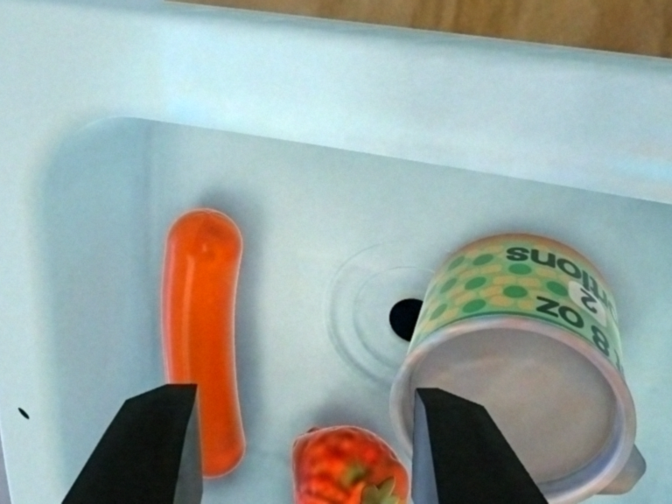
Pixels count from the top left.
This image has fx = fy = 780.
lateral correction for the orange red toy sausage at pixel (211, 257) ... left
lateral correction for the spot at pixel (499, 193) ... right
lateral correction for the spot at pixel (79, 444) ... left
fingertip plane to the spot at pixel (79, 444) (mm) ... 96
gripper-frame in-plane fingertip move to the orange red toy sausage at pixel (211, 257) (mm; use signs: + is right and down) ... (-33, +17)
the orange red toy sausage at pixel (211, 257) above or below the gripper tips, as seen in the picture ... above
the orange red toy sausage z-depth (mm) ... 254
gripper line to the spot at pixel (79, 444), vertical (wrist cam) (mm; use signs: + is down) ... +87
